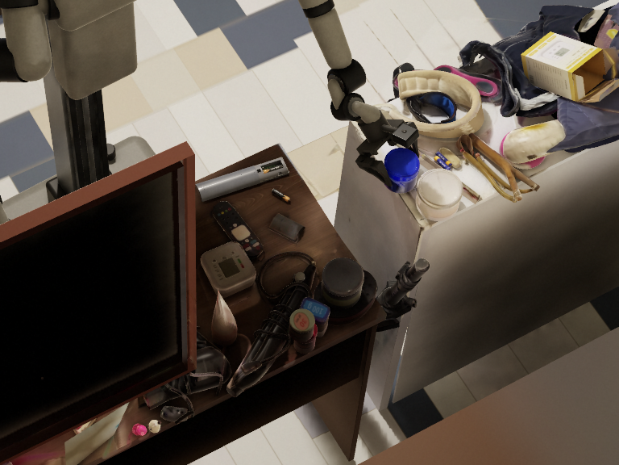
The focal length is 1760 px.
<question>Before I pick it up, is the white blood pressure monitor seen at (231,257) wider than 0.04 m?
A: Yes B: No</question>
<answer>A: Yes</answer>
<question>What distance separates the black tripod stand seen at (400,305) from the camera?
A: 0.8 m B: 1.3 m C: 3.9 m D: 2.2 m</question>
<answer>C: 3.9 m</answer>
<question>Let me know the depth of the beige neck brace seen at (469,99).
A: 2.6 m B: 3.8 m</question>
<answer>B: 3.8 m</answer>
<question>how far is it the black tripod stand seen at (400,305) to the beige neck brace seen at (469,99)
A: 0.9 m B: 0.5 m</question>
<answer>B: 0.5 m</answer>
